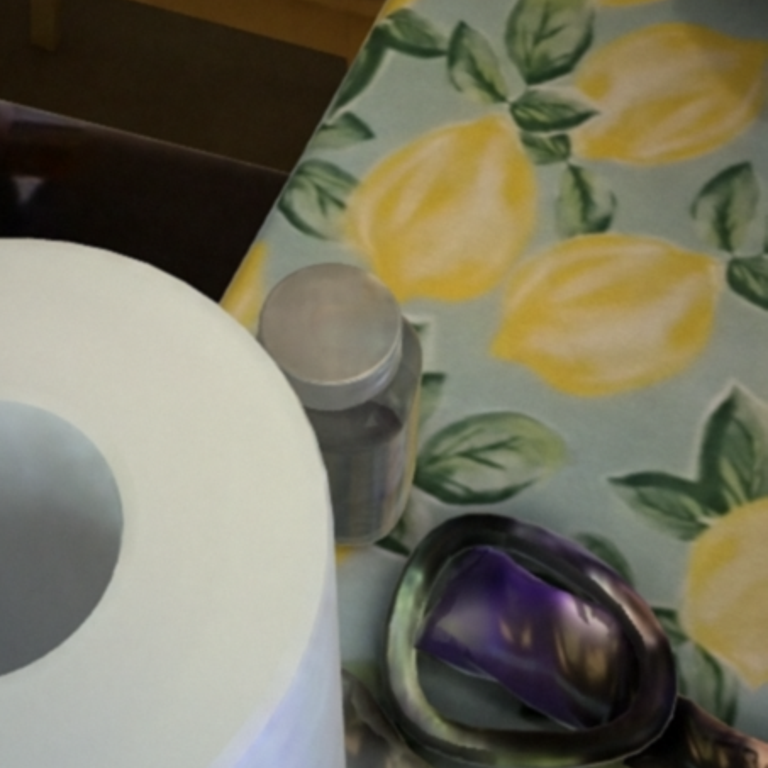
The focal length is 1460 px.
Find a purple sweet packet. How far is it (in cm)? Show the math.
Location: (531, 629)
Edge pixels: (512, 691), (563, 591)
Apparent size = sqrt((563 - 512)^2 + (691 - 591)^2) = 112 px
Real size ≈ 3.5 cm
Distance = focal length * real size / apparent size = 1460 * 3.5 / 112 = 45.6 cm
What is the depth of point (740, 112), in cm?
57.7
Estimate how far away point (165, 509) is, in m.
0.199
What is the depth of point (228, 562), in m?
0.195
